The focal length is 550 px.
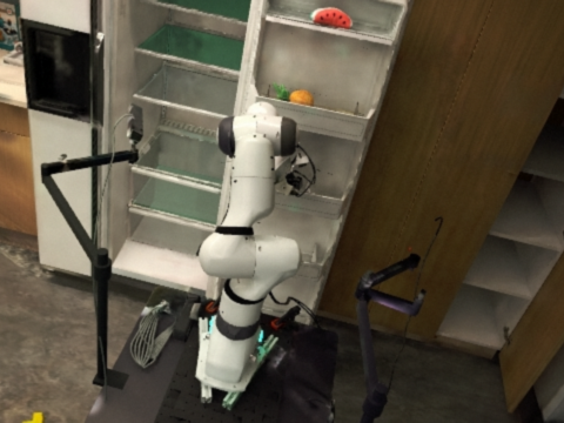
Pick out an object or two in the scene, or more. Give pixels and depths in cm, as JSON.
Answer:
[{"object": "open cupboard door", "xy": [534, 331], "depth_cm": 244.7}, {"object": "orange pineapple plushy", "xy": [297, 95], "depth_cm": 187.9}]

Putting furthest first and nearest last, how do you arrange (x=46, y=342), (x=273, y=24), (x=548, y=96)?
(x=46, y=342) → (x=548, y=96) → (x=273, y=24)

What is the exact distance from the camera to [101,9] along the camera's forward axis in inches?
74.87

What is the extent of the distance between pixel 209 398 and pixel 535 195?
2016mm

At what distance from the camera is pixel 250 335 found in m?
1.452

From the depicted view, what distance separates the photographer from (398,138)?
218.7cm

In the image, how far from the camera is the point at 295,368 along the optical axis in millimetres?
1588

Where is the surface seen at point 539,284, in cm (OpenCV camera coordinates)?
(115.3, 32.9, 251.5)

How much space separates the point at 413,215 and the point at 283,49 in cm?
92.4

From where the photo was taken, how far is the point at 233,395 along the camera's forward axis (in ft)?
4.728

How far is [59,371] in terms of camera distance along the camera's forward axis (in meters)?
2.313

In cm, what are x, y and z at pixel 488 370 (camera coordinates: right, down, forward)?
(102.9, 79.6, 279.9)

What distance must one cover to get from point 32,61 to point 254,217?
1272mm

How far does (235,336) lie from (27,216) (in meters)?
1.767

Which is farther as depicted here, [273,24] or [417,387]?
[417,387]

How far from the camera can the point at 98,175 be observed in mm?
2290

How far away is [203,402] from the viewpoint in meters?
1.423

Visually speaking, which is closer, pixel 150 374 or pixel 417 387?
pixel 150 374
